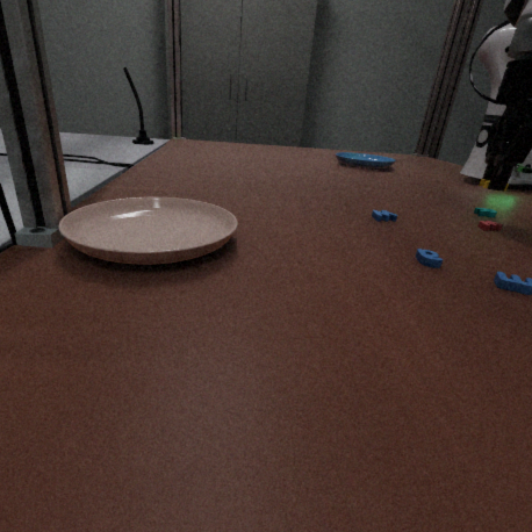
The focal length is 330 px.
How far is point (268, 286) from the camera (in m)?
0.32
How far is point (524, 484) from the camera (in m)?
0.16
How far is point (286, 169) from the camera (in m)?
0.97
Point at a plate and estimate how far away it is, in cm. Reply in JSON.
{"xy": [187, 221], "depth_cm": 46.0}
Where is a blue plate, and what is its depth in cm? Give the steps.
Position in the image: (366, 162)
Endpoints: (335, 157), (392, 164)
Apparent span = √((392 - 335)² + (164 - 157)²) = 57 px
Real span ≈ 18.1 cm
Distance = focal length · real span / apparent span = 330 · 18.1 / 57 = 104.8 cm
